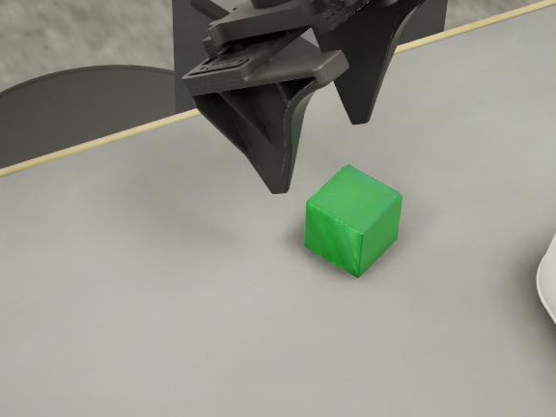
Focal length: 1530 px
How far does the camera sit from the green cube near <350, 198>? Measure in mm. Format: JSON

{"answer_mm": 855}

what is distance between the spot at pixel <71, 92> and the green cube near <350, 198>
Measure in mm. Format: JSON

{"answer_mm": 971}

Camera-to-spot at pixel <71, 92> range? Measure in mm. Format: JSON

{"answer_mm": 1777}

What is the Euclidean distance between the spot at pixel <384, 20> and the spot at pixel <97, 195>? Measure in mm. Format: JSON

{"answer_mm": 202}

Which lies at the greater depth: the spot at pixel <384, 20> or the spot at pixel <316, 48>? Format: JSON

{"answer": "spot at pixel <316, 48>"}

